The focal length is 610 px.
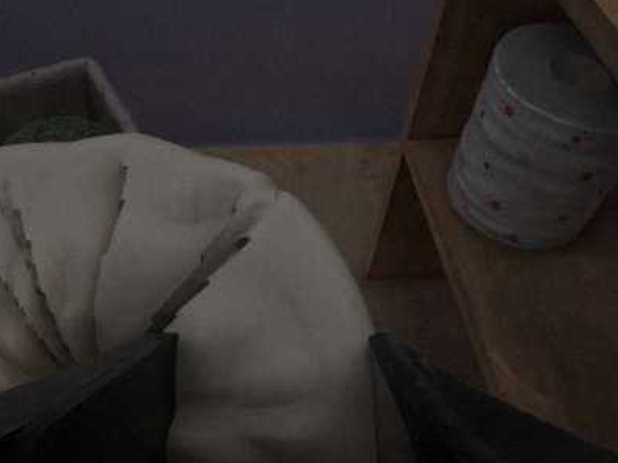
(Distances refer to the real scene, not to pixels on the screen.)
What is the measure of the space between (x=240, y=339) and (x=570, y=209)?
0.35 metres

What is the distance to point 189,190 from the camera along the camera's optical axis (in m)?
0.12

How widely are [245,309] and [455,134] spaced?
42.4 centimetres

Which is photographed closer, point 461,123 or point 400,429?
point 400,429

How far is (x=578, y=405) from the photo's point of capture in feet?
1.22

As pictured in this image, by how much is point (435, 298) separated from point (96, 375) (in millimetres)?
610

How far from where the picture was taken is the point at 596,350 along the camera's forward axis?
39.6 centimetres

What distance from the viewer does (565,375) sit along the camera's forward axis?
0.38 m

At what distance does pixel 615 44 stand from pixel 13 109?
0.52 m

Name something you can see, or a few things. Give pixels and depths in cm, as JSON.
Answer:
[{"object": "toilet paper roll", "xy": [545, 181], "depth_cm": 38.6}]

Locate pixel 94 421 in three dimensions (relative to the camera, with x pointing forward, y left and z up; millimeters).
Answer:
(71, 24, -21)

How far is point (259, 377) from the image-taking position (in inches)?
4.32

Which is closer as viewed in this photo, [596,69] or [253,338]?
[253,338]

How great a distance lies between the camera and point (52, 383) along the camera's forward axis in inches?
2.96

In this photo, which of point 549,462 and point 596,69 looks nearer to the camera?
point 549,462

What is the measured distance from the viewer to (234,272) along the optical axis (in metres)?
0.11

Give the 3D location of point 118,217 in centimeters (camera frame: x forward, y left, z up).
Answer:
(12.0, 3.7, 0.3)

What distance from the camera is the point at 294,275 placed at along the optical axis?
11.4 centimetres
